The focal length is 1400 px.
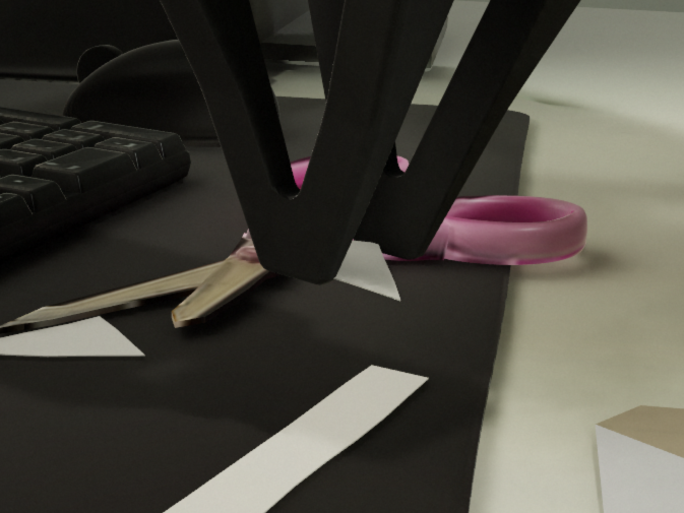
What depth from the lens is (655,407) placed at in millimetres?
280

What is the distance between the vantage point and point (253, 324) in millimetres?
318

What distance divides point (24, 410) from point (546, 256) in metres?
0.163

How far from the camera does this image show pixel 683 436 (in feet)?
0.875

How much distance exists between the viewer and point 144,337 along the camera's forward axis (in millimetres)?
306

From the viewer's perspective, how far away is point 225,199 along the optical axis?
436 mm

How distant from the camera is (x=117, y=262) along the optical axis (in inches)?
14.28

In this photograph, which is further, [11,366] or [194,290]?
[194,290]

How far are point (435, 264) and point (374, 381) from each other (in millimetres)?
96

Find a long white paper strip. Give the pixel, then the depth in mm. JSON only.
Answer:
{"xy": [284, 464], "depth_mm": 241}

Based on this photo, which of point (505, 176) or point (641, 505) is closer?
point (641, 505)

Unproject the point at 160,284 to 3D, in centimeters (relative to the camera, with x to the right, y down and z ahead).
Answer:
(-4.3, 0.7, 33.5)

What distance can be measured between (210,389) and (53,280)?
84 mm

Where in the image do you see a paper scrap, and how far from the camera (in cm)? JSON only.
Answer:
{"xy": [62, 338], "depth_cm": 30.0}

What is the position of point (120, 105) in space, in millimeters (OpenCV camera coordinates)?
(-83, -56, 523)

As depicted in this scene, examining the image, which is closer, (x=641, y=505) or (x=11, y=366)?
(x=641, y=505)

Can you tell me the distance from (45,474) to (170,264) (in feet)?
0.433

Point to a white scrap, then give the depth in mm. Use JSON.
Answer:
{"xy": [370, 267], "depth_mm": 248}

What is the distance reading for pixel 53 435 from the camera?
0.252m

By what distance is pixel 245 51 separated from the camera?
236mm
